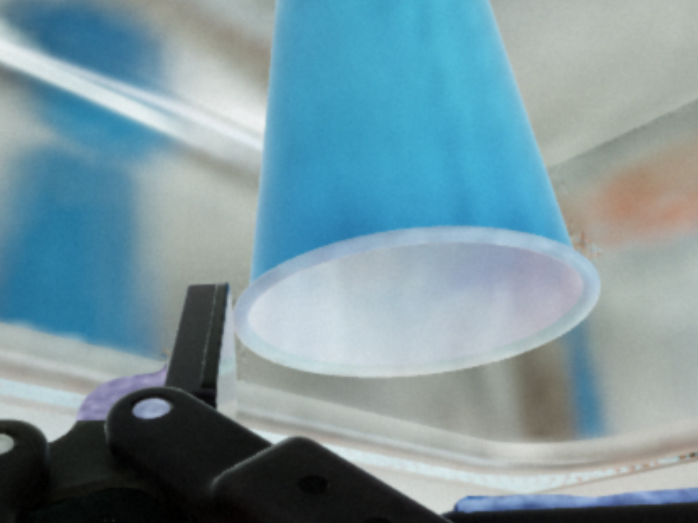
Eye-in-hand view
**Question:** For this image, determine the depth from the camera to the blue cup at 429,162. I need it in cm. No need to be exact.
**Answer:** Around 21 centimeters

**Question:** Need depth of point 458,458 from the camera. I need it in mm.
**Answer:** Around 378 millimeters

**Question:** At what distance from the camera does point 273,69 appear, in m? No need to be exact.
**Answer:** Around 0.25 meters

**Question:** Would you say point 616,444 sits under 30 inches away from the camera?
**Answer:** Yes

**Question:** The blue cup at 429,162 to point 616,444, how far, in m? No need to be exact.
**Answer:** Around 0.24 meters

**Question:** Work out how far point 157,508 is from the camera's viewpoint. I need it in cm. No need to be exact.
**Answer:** Around 11 centimeters

